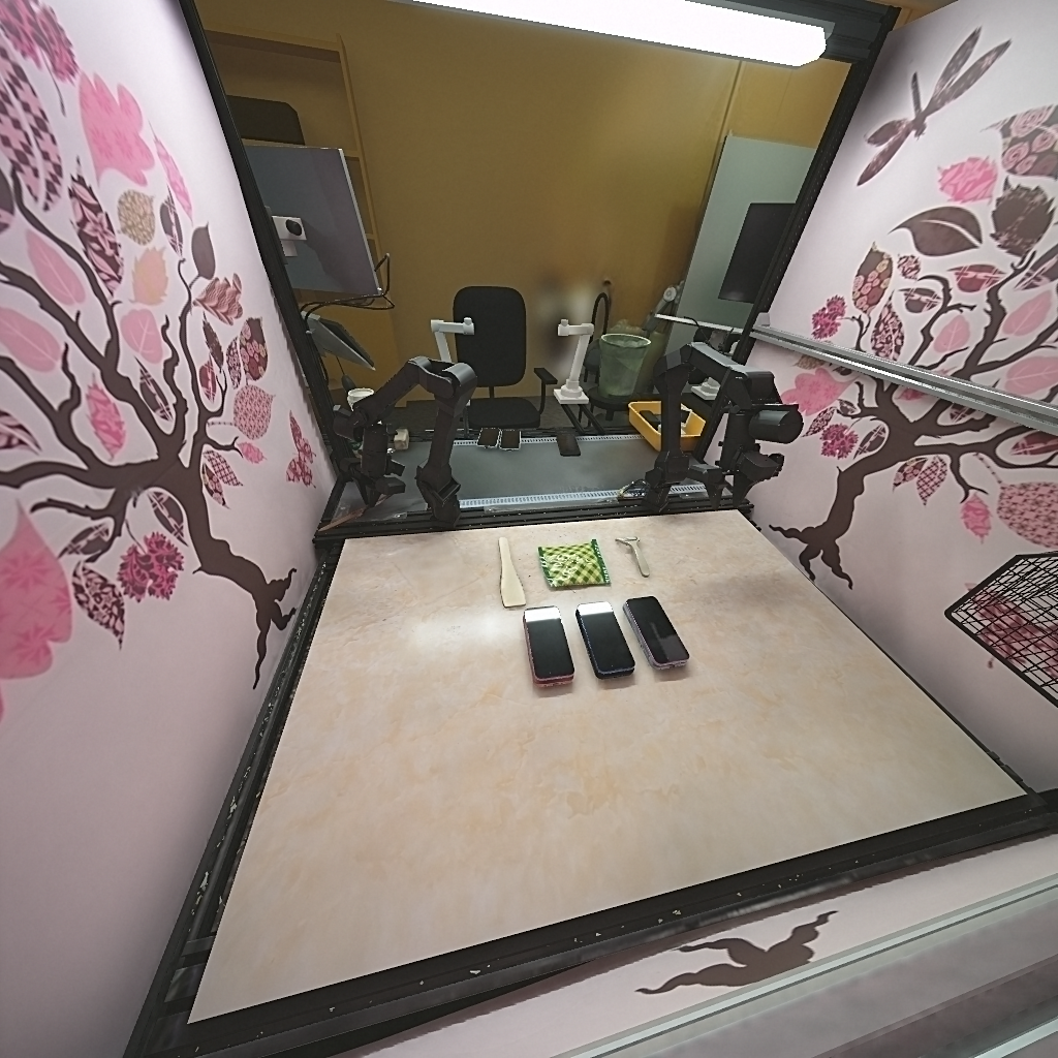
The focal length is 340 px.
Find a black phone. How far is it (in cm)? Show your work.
Pixel: (608, 627)
Opposite edges: (594, 602), (617, 671)
Size in the image = sqrt((617 - 594)**2 + (671 - 602)**2) = 73 px
Physical size ~ 14.4 cm
Depth = focal length * physical size / size in the image = 340 * 14.4 / 73 = 67.1 cm
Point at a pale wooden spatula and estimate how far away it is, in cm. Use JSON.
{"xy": [515, 589], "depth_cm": 74.3}
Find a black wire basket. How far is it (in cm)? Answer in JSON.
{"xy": [950, 617], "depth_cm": 33.9}
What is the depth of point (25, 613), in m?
0.291
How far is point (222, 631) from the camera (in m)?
0.514
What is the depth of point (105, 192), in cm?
37.7
